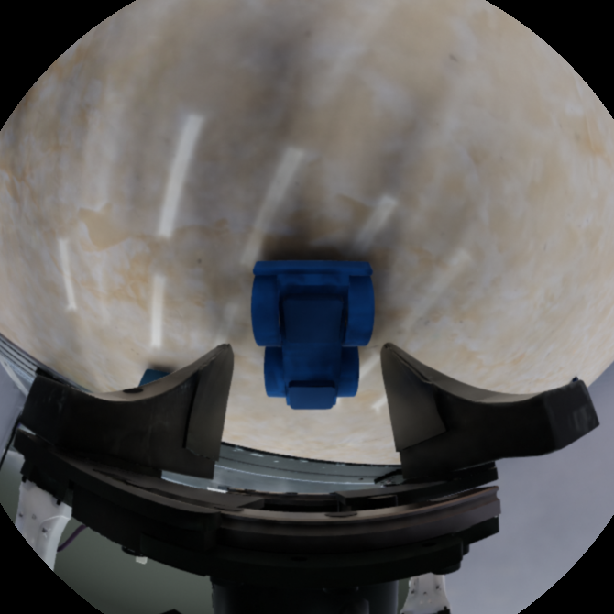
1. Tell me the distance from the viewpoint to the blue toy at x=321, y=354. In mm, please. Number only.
132
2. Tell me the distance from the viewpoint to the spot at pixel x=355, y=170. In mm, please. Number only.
97
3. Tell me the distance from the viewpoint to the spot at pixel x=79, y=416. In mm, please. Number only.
35
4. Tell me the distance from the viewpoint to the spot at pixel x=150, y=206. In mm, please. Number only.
103
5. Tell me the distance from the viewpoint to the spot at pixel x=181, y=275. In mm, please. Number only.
129
